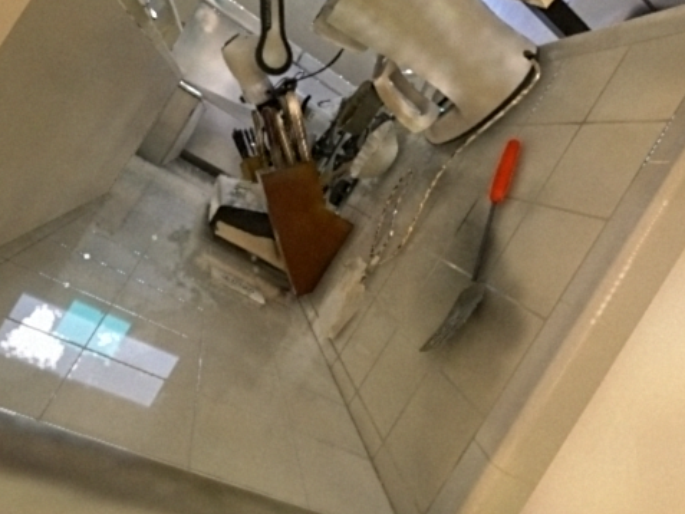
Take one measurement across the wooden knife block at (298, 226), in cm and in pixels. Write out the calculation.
Real size ≈ 13.9 cm
Opposite edges: (274, 234), (337, 214)
Size in pixels = sqrt((337 - 274)^2 + (234 - 214)^2) = 66 px
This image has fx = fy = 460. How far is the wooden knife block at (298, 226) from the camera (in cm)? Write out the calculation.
Depth = focal length * real size / size in pixels = 460 * 13.9 / 66 = 96.9 cm
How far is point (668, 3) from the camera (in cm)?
195.9
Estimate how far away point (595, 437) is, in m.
0.476
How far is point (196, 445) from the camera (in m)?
0.385
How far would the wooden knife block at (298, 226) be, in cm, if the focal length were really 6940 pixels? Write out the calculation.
Depth = focal length * real size / size in pixels = 6940 * 13.9 / 66 = 1461.6 cm
